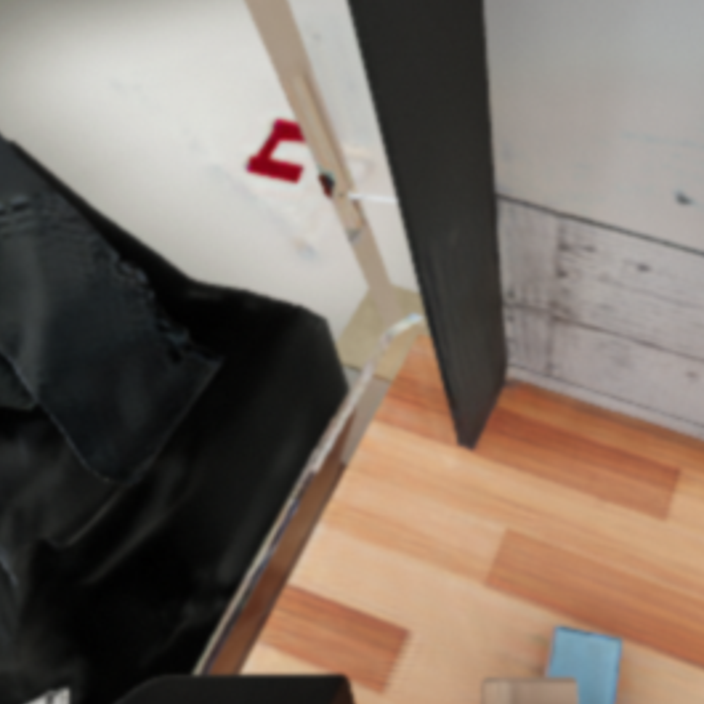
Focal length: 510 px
Need to know if the surface at x=22, y=251 is further from the camera than the surface at x=274, y=370.
no
Note to self: check how much farther the surface at x=413, y=293 is from the camera than the surface at x=75, y=498.
66.9 cm
Which of these two is further from the camera: the surface at x=516, y=341, the surface at x=11, y=697?
the surface at x=11, y=697
Between the surface at x=142, y=375 and the surface at x=516, y=341, how far is it?
19.6 cm
What's the camera depth reading for the surface at x=142, y=375?
32.0 cm
Give the 3D distance separating the surface at x=22, y=251 and the surface at x=274, y=370.
16.6 cm
